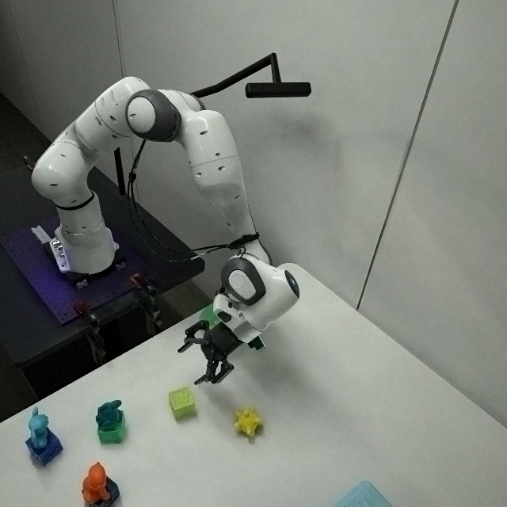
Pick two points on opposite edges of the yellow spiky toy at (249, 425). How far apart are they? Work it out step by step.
Physical size ≈ 6.3 cm
Endpoints: (242, 412), (255, 434)
Size in the image = sqrt((255 - 242)^2 + (434 - 412)^2) = 26 px
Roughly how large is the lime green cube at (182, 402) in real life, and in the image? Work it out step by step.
Physical size ≈ 7.4 cm
Endpoints: (177, 389), (187, 416)
Size in the image = sqrt((187 - 177)^2 + (416 - 389)^2) = 29 px
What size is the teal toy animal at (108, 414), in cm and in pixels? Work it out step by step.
Physical size ≈ 6.4 cm
Endpoints: (95, 421), (119, 409)
Size in the image = sqrt((119 - 95)^2 + (421 - 409)^2) = 27 px
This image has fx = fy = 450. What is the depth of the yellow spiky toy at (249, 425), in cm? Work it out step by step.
Depth = focal length * physical size / size in the image = 450 * 6.3 / 26 = 109.0 cm
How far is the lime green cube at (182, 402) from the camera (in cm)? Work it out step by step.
Depth = focal length * physical size / size in the image = 450 * 7.4 / 29 = 114.8 cm
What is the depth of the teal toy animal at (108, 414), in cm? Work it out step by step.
Depth = focal length * physical size / size in the image = 450 * 6.4 / 27 = 106.7 cm
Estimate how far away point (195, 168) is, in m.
0.96
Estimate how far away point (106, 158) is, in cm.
272.1
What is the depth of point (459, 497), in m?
1.08
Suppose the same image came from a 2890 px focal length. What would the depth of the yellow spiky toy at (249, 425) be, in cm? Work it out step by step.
Depth = focal length * physical size / size in the image = 2890 * 6.3 / 26 = 700.3 cm
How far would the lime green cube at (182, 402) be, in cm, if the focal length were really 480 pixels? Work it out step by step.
Depth = focal length * physical size / size in the image = 480 * 7.4 / 29 = 122.5 cm
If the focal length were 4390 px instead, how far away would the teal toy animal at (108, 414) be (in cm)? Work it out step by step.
Depth = focal length * physical size / size in the image = 4390 * 6.4 / 27 = 1040.6 cm
